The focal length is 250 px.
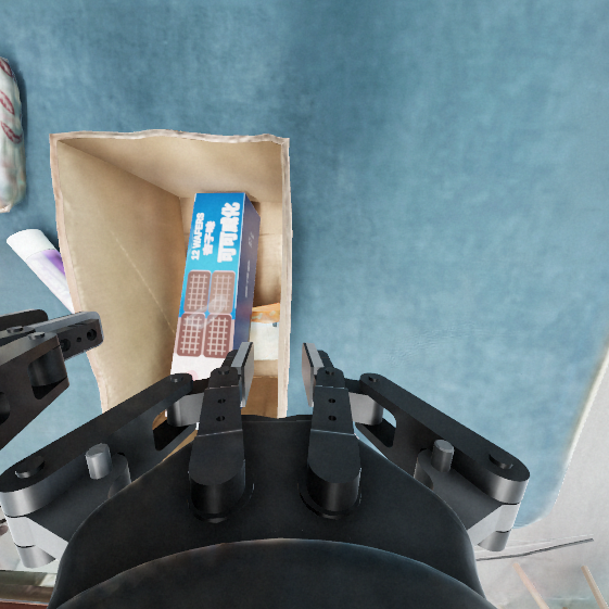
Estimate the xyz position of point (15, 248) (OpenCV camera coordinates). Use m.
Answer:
(-0.324, -0.062, 0.263)

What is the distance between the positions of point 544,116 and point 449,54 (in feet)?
0.38

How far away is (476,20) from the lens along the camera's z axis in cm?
26.2

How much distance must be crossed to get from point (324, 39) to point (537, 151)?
0.823 ft

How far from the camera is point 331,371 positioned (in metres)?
0.11

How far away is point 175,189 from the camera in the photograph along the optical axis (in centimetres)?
24.8

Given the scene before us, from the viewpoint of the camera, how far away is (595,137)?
0.29 meters

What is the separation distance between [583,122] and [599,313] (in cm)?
21.7

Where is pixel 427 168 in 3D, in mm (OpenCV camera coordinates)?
(133, -147, 288)

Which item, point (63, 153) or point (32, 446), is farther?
point (32, 446)

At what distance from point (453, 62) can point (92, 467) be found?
1.330ft

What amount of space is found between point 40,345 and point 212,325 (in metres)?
0.13

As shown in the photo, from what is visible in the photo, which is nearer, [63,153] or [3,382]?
[3,382]

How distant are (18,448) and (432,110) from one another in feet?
2.41

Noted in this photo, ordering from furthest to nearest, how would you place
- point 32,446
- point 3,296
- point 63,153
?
point 32,446 → point 3,296 → point 63,153

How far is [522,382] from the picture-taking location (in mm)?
345

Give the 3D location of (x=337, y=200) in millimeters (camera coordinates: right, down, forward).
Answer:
(36, -117, 293)

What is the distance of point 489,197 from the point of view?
29.6 cm

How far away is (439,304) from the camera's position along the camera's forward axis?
0.32m

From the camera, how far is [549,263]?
1.025 feet

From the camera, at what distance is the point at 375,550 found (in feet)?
0.08

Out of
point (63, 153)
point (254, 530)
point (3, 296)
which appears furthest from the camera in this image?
point (3, 296)
